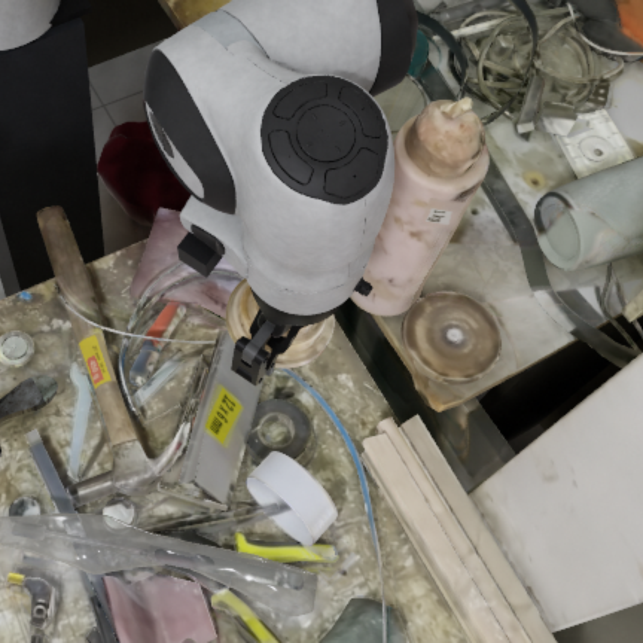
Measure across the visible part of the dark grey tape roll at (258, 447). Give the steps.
Real size ≈ 5.9 cm
Edge pixels: (251, 425), (309, 441)
Apparent size = sqrt((309 - 251)^2 + (441 - 425)^2) = 60 px
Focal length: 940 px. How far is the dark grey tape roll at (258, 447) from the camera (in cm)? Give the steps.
Depth = focal length * real size / apparent size = 940 * 5.9 / 60 = 92.4 cm
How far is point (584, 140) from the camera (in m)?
1.028
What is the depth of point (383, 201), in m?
0.521
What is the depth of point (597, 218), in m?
0.883
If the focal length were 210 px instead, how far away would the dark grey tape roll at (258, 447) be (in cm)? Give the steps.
Depth = focal length * real size / apparent size = 210 * 5.9 / 60 = 20.6 cm
